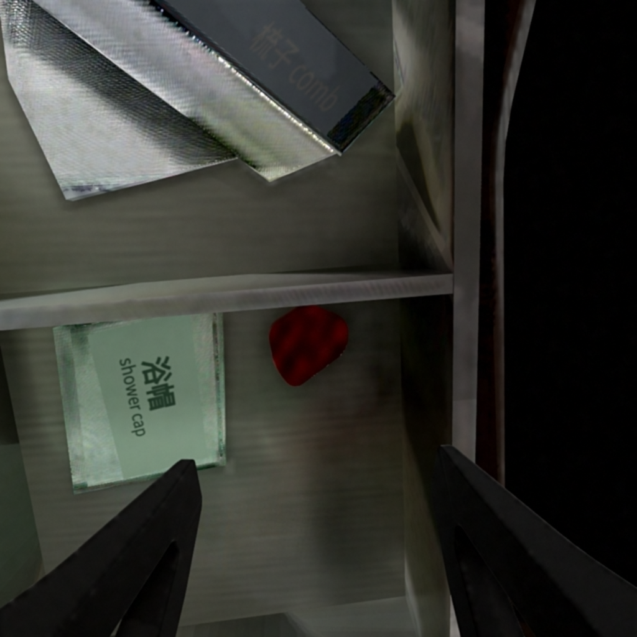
1. At what distance from the camera does the surface at <203, 379> appear? Round it.
0.21 m
2. At what distance from the camera does the surface at <455, 570> appear? Round it.
0.07 m
3. At what distance from the camera does the long dark slim box near <300, 82> appear? Round it.
0.16 m
4. At what distance from the camera does the surface at <99, 425> appear? Round it.
0.21 m
5. At what distance from the camera does the small red block near <293, 346> appear? Round it.
0.20 m
